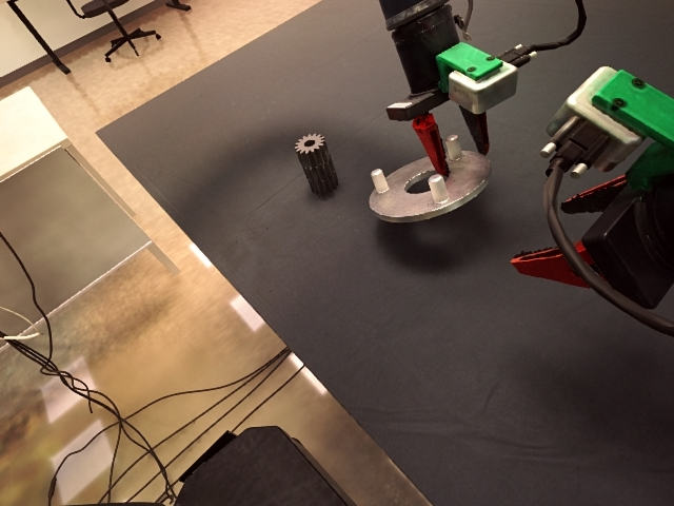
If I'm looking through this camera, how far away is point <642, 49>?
Relative to the camera, point <642, 49> sits at a depth of 581 mm.
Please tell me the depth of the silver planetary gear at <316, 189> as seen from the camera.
From where the picture was taken, the silver planetary gear at <316, 189> is about 539 mm away.
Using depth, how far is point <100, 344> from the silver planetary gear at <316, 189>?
The distance from point <100, 344> to the silver planetary gear at <316, 189> is 1573 mm.
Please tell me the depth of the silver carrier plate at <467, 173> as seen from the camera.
From the viewpoint of this photo, the silver carrier plate at <467, 173> is 396 mm away.
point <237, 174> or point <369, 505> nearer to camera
From the camera's viewpoint, the closer of point <237, 174> and point <369, 505> is point <237, 174>.
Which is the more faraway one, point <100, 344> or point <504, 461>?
Depth comparison of point <100, 344> and point <504, 461>: the farther is point <100, 344>.
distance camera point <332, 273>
From the look of it, point <332, 273> is 451 mm from the camera.
